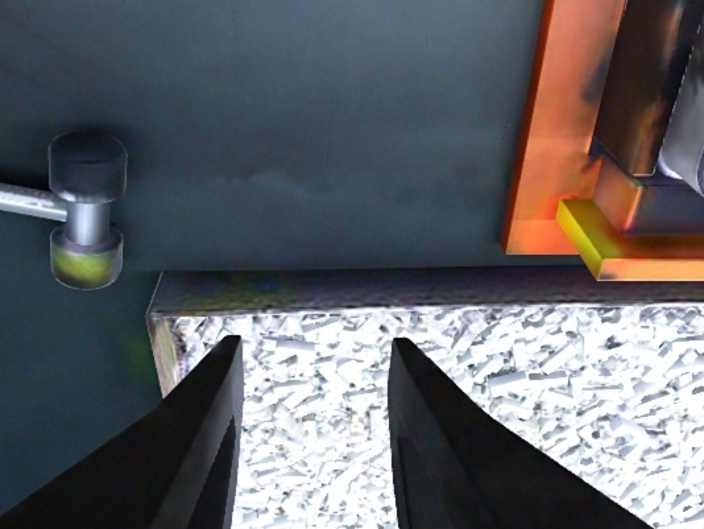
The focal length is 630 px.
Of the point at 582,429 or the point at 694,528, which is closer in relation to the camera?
the point at 582,429

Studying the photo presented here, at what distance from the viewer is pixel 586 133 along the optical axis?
0.24 metres

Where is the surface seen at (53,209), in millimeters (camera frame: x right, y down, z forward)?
(-113, -21, 231)

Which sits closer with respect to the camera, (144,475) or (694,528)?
(144,475)

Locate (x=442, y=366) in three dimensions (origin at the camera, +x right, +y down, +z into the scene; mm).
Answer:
(39, 44, 279)

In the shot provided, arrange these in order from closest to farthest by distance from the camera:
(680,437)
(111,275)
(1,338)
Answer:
(111,275) < (1,338) < (680,437)

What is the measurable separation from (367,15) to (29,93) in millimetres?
126

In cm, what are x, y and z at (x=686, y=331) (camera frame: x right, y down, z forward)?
(14.4, 2.9, 28.2)

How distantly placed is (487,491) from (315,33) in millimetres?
188

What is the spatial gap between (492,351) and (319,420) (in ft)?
0.28

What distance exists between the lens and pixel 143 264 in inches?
10.57

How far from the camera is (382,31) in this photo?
0.725 ft

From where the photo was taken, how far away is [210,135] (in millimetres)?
238

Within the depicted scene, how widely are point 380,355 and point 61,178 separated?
0.481ft

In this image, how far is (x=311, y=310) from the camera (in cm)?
25.0

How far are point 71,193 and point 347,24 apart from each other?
0.374 feet

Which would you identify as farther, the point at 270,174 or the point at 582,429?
the point at 582,429

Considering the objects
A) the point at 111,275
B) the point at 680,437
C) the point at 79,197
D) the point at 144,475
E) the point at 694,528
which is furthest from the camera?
the point at 694,528

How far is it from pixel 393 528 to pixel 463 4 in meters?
0.26

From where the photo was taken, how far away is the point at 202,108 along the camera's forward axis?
233mm

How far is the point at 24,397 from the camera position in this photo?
30.8 cm

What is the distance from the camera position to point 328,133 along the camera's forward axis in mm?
241

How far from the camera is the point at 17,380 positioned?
11.87 inches
